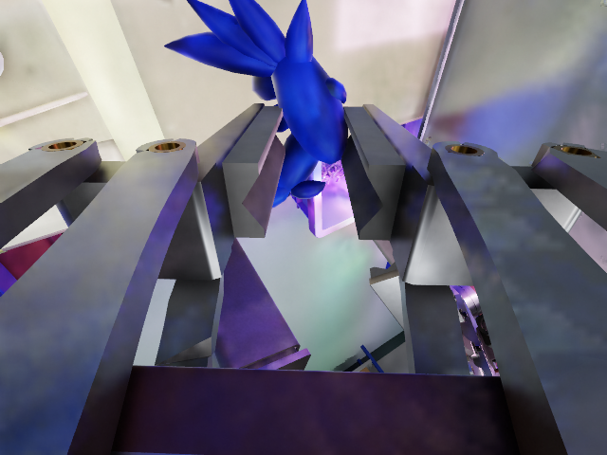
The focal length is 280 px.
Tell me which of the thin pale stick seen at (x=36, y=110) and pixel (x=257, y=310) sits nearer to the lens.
The thin pale stick seen at (x=36, y=110).

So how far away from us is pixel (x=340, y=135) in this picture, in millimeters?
105 mm.

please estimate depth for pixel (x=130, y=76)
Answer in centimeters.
15.2 cm.

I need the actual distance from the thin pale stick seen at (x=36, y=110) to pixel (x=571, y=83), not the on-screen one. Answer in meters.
0.321 m.

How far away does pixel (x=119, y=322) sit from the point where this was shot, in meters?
0.019 m.

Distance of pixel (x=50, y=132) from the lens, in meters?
0.149 m.

